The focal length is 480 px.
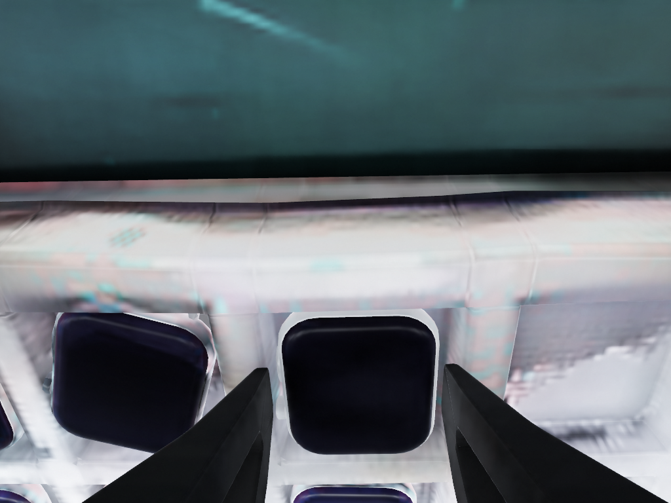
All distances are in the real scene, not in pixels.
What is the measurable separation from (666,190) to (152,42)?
15.2 centimetres

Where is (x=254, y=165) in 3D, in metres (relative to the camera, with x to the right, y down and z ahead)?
(-0.025, -0.027, 0.148)

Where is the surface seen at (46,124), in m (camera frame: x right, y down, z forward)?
(-0.087, -0.038, 0.143)

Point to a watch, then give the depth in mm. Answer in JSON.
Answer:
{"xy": [368, 375], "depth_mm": 112}

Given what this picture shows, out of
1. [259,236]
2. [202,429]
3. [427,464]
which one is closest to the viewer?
[202,429]

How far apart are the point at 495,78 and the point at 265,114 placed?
0.219 feet

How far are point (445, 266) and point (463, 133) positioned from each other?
62mm

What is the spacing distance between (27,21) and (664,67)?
176mm

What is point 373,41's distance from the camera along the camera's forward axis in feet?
0.431

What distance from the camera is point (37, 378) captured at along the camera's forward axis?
0.118m

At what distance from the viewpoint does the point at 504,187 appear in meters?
0.141

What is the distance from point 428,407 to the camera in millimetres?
116

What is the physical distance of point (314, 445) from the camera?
0.122 metres

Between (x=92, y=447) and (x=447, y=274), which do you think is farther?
(x=92, y=447)

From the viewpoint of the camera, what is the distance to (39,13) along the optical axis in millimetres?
130

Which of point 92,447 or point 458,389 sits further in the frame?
point 92,447

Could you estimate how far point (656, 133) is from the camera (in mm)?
141

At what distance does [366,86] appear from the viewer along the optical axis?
0.449 ft
